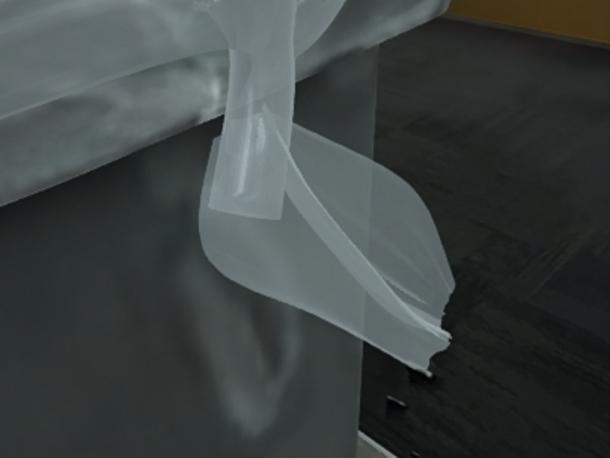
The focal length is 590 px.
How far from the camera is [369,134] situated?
0.251m

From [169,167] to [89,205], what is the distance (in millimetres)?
26

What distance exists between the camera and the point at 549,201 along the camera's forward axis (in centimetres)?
146.0

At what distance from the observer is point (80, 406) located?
191 millimetres

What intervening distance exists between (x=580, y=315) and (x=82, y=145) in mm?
1160

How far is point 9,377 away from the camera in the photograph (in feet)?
0.551

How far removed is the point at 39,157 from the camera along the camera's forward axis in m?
0.130

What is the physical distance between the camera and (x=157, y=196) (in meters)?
0.181

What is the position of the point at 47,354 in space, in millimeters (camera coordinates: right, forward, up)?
(-75, 174, -37)

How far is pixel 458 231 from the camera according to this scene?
4.513ft

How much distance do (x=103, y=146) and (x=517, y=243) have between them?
4.255 feet

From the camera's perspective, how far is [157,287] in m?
0.195

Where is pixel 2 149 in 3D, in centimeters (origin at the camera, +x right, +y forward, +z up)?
(-6.1, 12.3, 1.6)

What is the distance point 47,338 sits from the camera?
0.172 meters

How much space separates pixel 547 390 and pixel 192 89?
98.5 centimetres

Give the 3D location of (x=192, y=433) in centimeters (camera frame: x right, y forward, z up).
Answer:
(-4.6, 23.9, -8.4)
